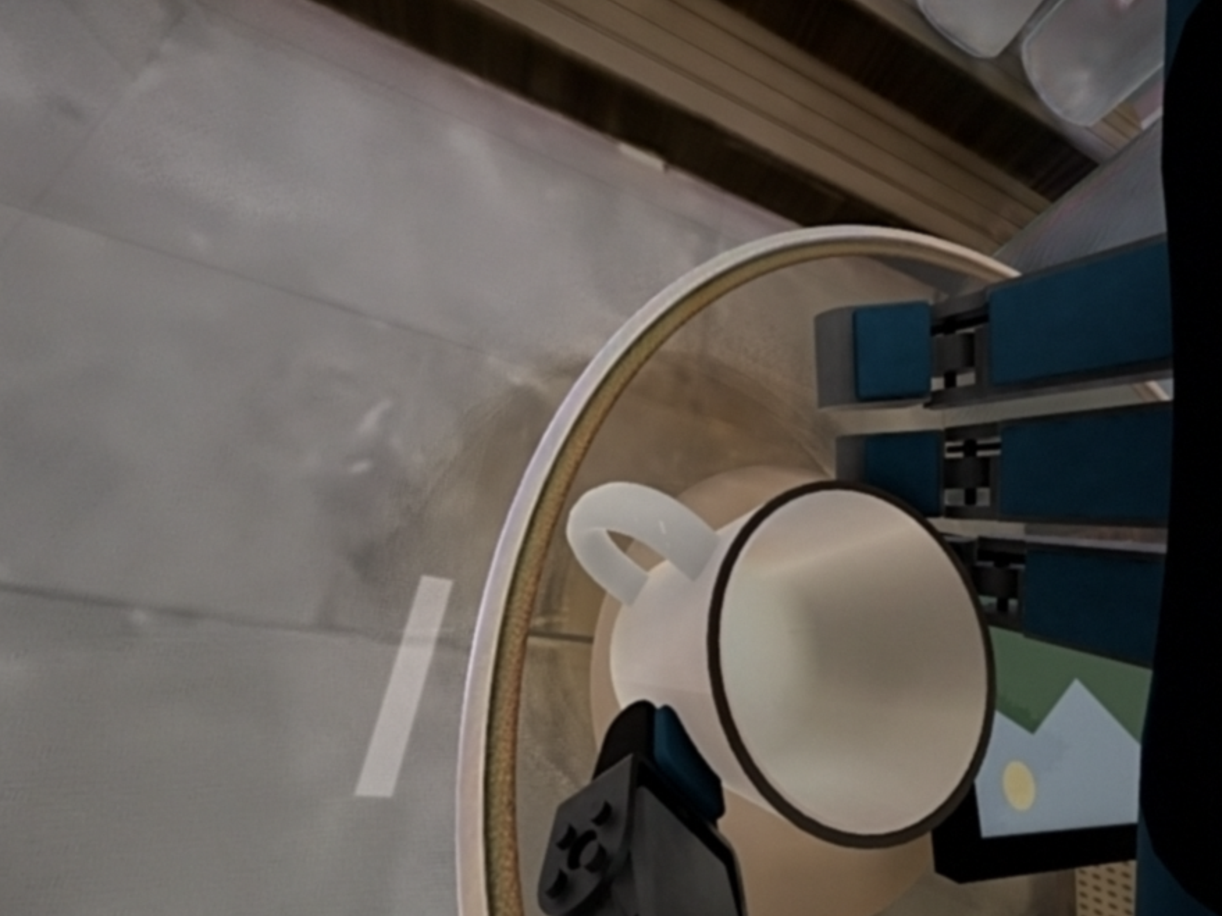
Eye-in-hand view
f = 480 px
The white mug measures 6.5 cm across.
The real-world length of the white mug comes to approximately 10.8 cm.
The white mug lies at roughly 18.0 cm from the camera.
